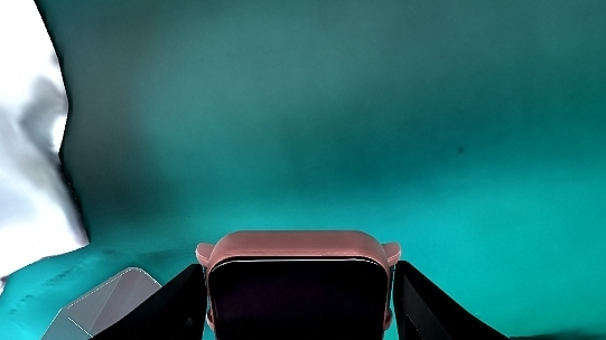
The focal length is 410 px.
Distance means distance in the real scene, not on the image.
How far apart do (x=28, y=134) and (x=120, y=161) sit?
35 millimetres

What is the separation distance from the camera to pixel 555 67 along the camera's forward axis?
152mm

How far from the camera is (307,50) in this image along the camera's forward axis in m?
0.15

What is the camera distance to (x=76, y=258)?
0.20m

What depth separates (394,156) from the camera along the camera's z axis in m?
0.17

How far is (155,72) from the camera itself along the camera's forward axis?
0.503ft

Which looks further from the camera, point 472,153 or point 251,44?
point 472,153

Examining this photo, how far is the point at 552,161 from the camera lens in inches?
6.74

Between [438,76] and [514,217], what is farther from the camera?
[514,217]

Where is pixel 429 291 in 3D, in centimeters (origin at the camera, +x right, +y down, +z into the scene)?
(2.8, 2.7, 9.2)

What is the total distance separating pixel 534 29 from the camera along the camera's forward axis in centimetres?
14.6

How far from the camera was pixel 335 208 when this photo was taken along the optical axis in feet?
0.60

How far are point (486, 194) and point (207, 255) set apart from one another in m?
0.13

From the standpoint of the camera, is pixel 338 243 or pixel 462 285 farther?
pixel 462 285

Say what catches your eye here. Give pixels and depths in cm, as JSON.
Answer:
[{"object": "pink watch case", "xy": [264, 276], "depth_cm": 10.0}]

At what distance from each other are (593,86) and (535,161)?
0.04 meters

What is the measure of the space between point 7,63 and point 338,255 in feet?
0.46

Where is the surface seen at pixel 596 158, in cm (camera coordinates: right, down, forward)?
(12.2, -0.5, 17.0)
